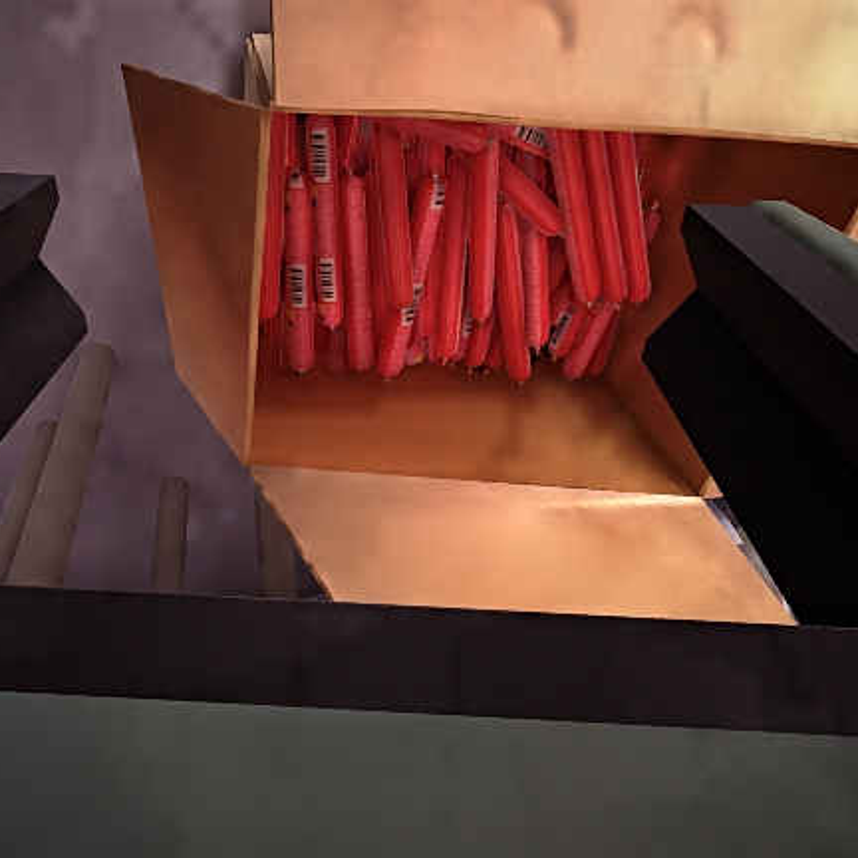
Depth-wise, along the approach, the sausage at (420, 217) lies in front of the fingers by 334 mm.
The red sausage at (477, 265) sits 372 mm from the gripper's fingertips.
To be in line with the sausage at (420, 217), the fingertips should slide 22 mm right.
